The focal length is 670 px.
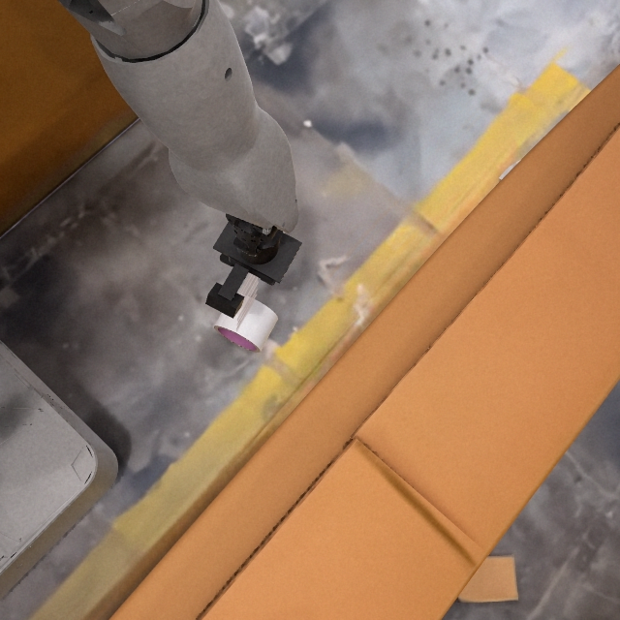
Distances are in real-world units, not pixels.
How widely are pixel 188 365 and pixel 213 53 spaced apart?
891mm

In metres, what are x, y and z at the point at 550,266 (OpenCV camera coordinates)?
(0.229, -0.041, 0.637)

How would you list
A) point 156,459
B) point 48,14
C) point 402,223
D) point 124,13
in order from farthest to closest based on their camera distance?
point 402,223
point 156,459
point 48,14
point 124,13

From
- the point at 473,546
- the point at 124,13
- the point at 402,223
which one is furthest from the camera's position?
the point at 402,223

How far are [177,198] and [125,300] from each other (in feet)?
0.81

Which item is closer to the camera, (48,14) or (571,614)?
(48,14)

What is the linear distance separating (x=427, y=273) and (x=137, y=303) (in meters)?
0.84

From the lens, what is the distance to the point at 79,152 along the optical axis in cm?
135.3

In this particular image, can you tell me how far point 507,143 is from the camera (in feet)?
5.03

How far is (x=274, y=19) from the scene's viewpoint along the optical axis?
1553 millimetres

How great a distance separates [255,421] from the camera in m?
1.31

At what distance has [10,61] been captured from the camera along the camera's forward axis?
102.4cm

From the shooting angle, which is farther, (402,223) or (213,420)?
(402,223)

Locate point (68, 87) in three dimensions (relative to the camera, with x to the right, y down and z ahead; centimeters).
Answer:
(-42.5, -39.1, 117.8)

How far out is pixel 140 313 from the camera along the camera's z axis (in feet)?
4.40

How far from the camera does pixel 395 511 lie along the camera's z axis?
0.56 m

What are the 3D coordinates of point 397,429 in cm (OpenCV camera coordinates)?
(7.7, 10.5, 58.9)

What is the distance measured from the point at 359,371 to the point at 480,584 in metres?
0.84

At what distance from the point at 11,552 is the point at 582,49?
161.0 cm

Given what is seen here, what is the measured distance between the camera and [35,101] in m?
1.13

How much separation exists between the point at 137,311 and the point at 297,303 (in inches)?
12.75

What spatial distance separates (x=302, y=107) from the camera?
1501 millimetres

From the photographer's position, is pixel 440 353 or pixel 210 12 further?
pixel 440 353
